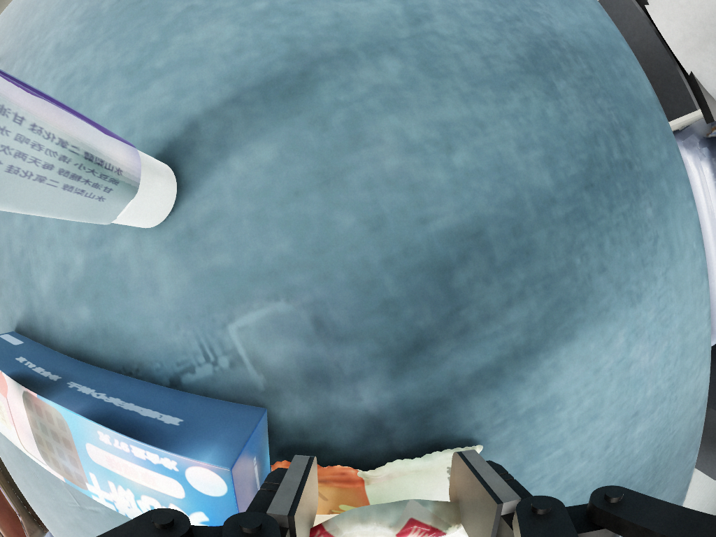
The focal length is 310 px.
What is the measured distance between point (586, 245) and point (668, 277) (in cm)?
8.7

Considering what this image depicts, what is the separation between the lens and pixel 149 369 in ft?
0.42

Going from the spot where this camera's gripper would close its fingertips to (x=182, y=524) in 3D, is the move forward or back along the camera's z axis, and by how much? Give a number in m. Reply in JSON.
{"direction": "back", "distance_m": 0.043}

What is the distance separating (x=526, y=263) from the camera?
12.8cm

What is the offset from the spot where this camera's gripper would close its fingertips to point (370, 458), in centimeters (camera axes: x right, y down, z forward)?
(-0.3, 2.0, 4.6)

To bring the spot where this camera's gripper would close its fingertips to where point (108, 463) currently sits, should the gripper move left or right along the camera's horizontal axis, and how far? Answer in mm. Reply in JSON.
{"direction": "left", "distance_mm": 112}

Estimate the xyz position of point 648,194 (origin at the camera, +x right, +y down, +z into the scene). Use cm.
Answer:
(17.8, -4.5, 12.8)

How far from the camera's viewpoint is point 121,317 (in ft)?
0.41

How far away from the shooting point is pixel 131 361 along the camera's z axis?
12.7cm

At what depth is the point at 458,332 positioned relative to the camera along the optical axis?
0.13 meters

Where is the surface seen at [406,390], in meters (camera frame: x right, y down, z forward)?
(0.021, 0.054, 0.129)

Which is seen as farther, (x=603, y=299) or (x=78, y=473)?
(x=603, y=299)

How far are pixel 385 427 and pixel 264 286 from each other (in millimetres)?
84

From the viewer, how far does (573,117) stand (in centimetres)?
12.6

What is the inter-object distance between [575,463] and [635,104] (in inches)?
9.20

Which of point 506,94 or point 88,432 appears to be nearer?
point 88,432

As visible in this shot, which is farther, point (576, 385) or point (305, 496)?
point (576, 385)

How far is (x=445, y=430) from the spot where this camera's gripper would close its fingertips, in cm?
5.7

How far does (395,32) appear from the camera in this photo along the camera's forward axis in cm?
12.4

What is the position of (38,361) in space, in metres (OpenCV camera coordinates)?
(-0.185, 0.054, 0.106)

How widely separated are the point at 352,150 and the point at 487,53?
0.09m

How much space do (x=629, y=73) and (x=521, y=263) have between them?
17.4 cm

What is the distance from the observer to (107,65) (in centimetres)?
12.1

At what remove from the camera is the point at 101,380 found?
11.4 cm
